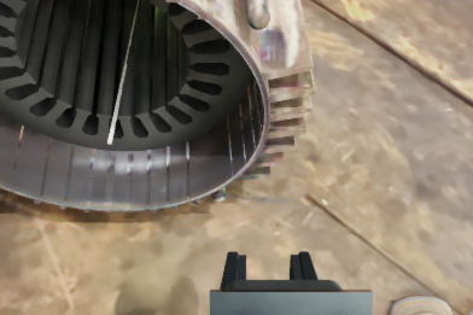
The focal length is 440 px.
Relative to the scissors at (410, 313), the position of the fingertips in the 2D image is higher.
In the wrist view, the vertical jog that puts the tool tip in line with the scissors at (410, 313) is 5.6 centimeters down.
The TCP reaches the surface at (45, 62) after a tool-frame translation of 10.5 centimeters left, 6.8 centimeters up and 8.0 centimeters forward.
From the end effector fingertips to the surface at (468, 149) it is 19.7 centimeters.
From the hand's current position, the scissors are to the right.
